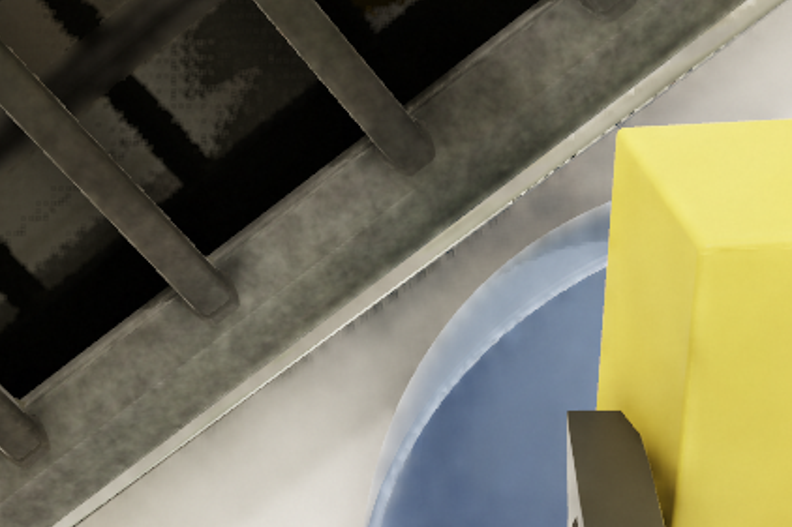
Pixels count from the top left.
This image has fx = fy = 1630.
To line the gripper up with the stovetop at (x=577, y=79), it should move 0.3 inches to the left and 0.4 inches up.
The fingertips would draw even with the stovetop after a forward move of 6.7 inches.
